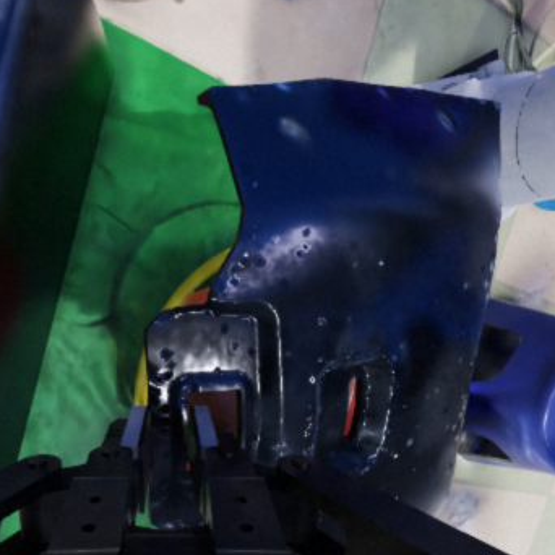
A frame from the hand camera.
Can you measure the surface at (8, 234) to the surface at (348, 502)? Reply in plain English.
277 mm
What's the straight distance from the surface at (266, 352) over to the surface at (443, 2)? Reply in plain English.
Just about 597 mm.
What depth does the camera see the surface at (174, 520) at? Reply in plain English.
Approximately 142 mm.
Straight-line distance, the surface at (411, 47) to the surface at (546, 8)? Reply in plain English.
roughly 221 mm
